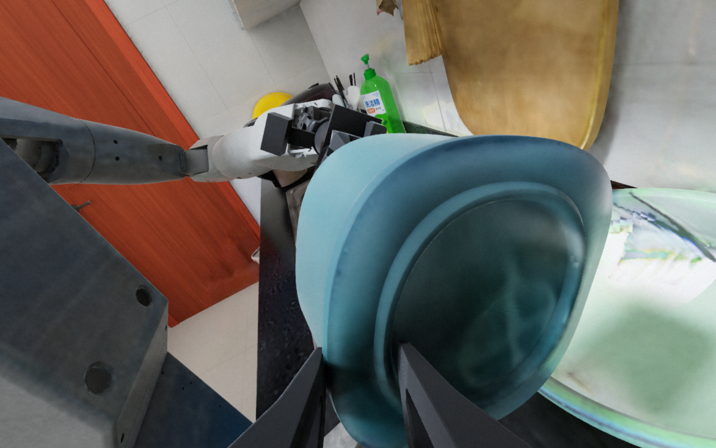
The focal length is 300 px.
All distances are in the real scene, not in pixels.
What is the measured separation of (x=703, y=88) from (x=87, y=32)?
2.044m

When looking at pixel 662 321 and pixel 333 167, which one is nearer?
pixel 333 167

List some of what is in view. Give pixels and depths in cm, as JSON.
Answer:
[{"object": "blue plastic container", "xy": [502, 209], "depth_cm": 10.8}]

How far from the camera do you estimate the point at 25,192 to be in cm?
28.7

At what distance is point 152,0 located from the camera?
1.346 meters

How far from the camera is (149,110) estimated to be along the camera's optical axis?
151.8 centimetres

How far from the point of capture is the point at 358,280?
88mm

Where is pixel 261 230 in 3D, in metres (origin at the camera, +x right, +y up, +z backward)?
(-0.293, -0.017, -0.888)

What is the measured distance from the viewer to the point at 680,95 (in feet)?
0.985

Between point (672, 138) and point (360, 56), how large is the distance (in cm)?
96.8

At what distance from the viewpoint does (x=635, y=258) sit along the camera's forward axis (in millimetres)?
363

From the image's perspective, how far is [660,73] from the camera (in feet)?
1.002

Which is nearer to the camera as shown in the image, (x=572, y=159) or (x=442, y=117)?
(x=572, y=159)

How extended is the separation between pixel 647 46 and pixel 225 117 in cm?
175.5

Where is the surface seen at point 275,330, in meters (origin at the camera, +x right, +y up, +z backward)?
(-0.146, -0.187, -0.522)

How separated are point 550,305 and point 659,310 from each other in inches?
11.76

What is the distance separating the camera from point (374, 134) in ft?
1.166

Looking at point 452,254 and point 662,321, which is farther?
point 662,321
